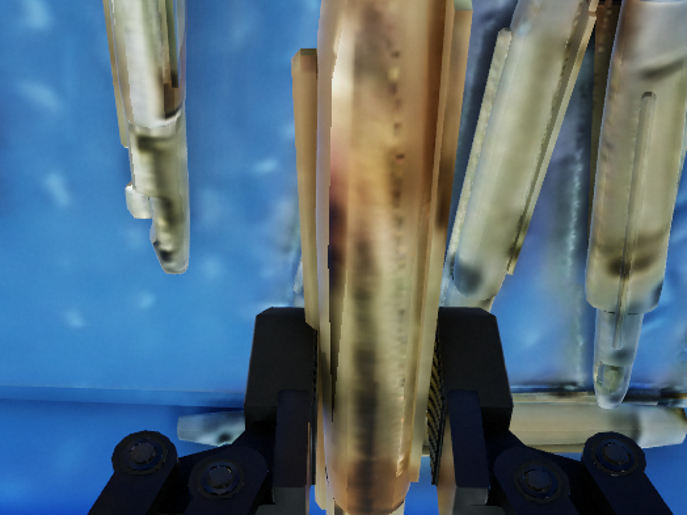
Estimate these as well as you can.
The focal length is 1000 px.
Of the spot at (x=661, y=478) and the spot at (x=497, y=498), the camera is closer to the spot at (x=497, y=498).
The segment joining the spot at (x=93, y=416) and the spot at (x=275, y=267) has a length of 10.6 cm.
Comparing the spot at (x=275, y=267) with the spot at (x=357, y=157), the nearer to the camera is the spot at (x=357, y=157).
Along the camera's viewing axis, the spot at (x=62, y=271) is 29.7 cm out.
The estimated depth of the spot at (x=93, y=416) from the camera is 35.8 cm.
Relative to the camera, the spot at (x=569, y=219) sits at a depth of 27.9 cm.
As the crow flies, the spot at (x=357, y=157) to the spot at (x=497, y=498) is 4.5 cm.
